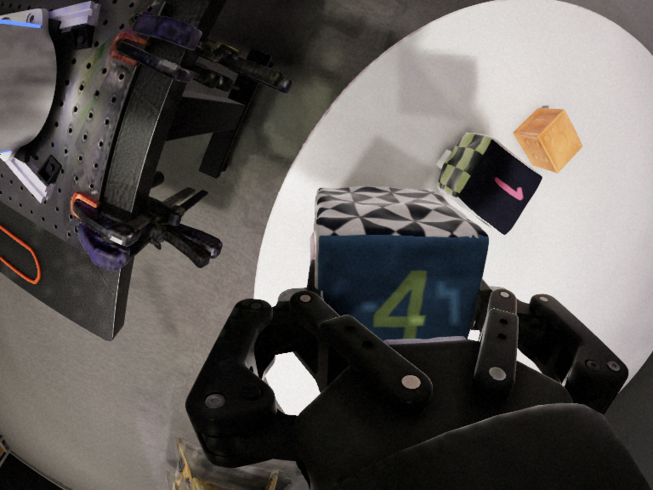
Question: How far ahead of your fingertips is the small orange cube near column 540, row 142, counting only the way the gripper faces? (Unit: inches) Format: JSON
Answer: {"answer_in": 5.8}

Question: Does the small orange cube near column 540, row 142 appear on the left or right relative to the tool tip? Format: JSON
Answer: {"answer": "right"}

